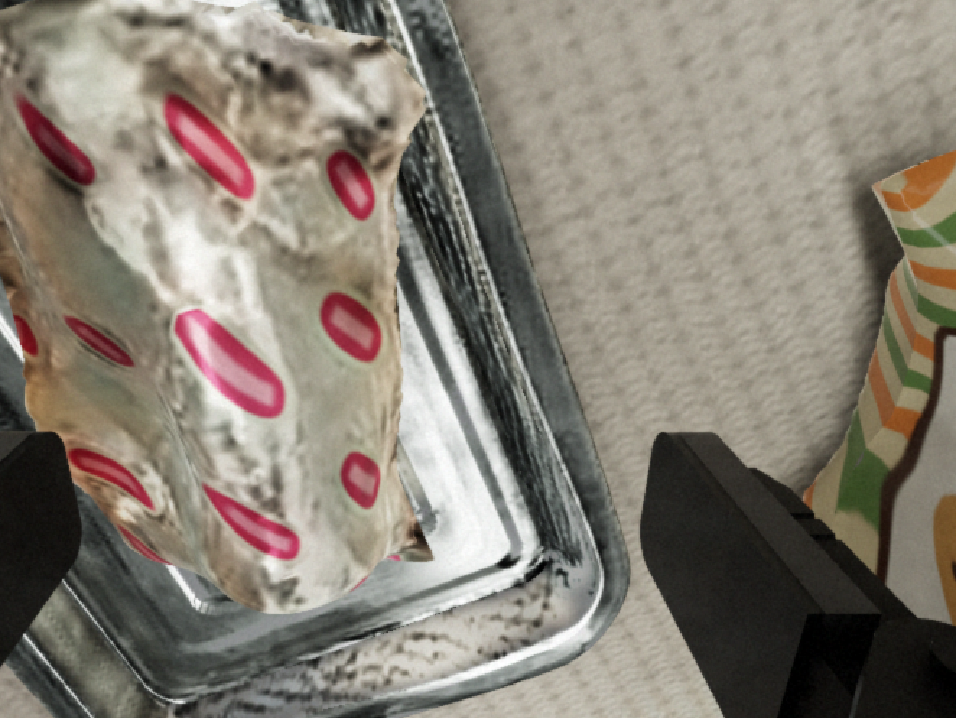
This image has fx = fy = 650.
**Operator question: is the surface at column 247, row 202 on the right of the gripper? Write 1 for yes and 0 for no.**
0

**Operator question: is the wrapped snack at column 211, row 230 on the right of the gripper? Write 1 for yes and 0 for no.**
0

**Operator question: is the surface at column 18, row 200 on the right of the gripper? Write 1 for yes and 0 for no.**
0

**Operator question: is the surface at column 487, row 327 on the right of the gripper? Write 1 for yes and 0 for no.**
1

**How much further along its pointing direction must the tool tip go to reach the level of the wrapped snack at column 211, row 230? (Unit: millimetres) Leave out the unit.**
38

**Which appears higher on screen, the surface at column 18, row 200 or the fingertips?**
the surface at column 18, row 200

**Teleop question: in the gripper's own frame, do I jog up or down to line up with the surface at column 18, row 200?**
up

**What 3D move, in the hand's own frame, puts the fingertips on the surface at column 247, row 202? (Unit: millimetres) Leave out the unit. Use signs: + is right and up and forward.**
[-23, 35, 39]

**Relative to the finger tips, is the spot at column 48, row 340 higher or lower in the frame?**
higher

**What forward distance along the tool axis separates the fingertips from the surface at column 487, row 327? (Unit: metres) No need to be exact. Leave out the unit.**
0.07

